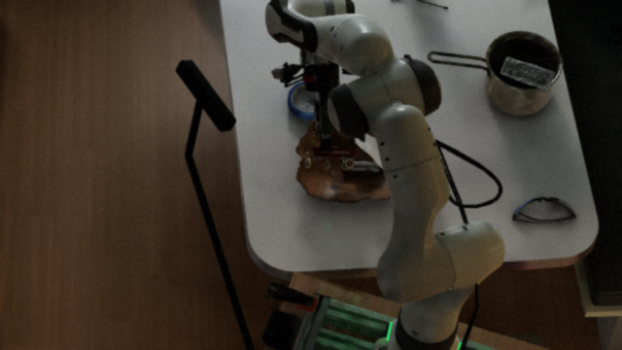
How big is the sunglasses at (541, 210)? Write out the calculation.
Actual size ≈ 12.7 cm
Edges: (515, 210), (572, 210)
Apparent size = 572 - 515 = 57 px
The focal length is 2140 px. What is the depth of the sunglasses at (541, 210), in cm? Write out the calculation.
Depth = focal length * actual size / apparent size = 2140 * 12.7 / 57 = 476.8 cm
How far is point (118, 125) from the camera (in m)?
5.560
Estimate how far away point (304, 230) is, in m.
4.517
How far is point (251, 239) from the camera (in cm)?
449.3
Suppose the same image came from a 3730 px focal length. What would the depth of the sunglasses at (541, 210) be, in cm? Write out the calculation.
Depth = focal length * actual size / apparent size = 3730 * 12.7 / 57 = 831.1 cm
